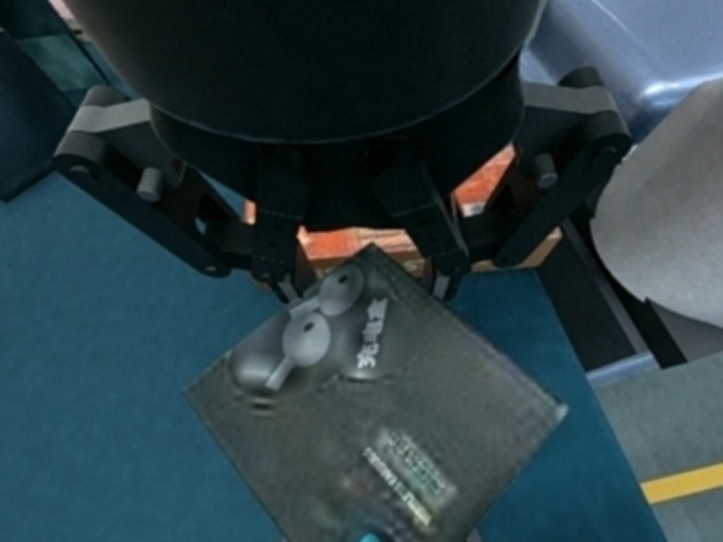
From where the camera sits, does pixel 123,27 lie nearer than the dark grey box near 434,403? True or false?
true
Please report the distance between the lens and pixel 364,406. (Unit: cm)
It's 12.5 cm away.
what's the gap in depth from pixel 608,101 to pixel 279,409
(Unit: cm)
Pixel 279,409 sits 4.8 cm further back.
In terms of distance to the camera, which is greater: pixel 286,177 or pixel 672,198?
That's pixel 672,198.
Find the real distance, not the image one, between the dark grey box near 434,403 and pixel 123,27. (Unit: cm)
I get 12.4 cm.
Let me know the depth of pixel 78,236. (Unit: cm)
It's about 32.5 cm away.
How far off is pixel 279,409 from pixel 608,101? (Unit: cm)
Around 13.6 cm, point to point.
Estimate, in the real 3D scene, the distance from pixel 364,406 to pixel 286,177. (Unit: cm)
Around 8.6 cm.
